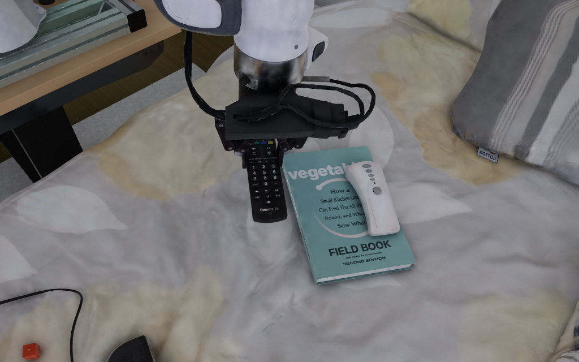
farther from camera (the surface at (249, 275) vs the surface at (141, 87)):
The surface at (141, 87)
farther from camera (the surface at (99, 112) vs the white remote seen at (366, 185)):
The surface at (99, 112)
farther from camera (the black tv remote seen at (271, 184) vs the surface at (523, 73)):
The surface at (523, 73)
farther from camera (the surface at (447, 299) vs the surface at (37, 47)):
The surface at (37, 47)
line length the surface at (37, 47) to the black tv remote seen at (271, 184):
54.1 cm
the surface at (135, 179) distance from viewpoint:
82.0 cm
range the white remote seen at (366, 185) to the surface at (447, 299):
21.3 cm
